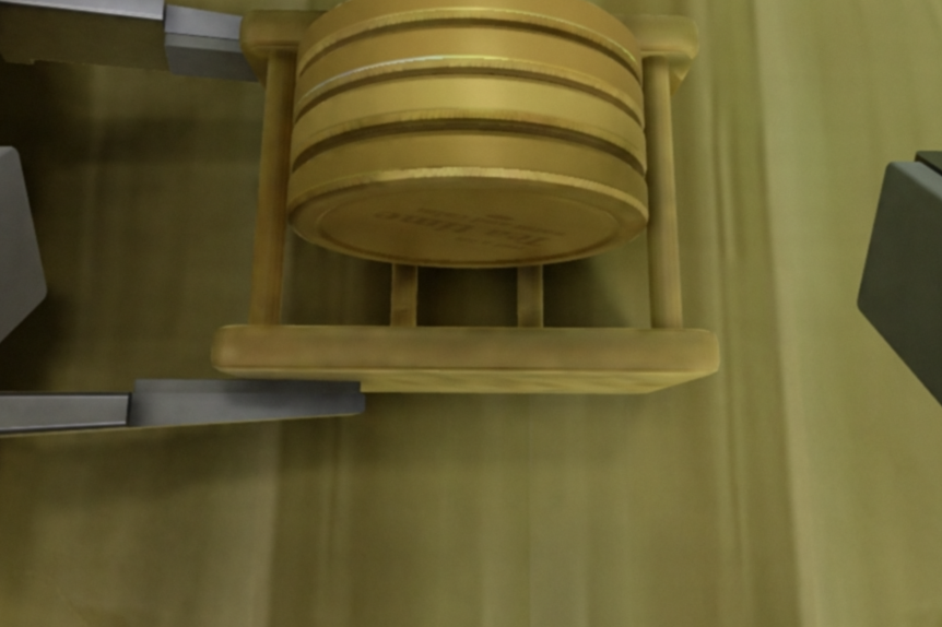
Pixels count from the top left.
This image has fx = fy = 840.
wrist frame vert delta from the gripper's centerline to the wooden coaster located at 479,47: 0.6 cm up.
fingertip-to-light wooden coaster holder located at 272,49 lateral offset: 4.2 cm to the left.
approach-axis distance from the jaw tips to the wooden coaster located at 479,47: 6.7 cm.
the wooden coaster located at 479,47 sideways distance from gripper: 0.3 cm to the right.
forward gripper travel left to the light wooden coaster holder located at 272,49: 9.9 cm.
forward gap from the jaw tips along the gripper's axis to the surface at 358,584: 8.2 cm.
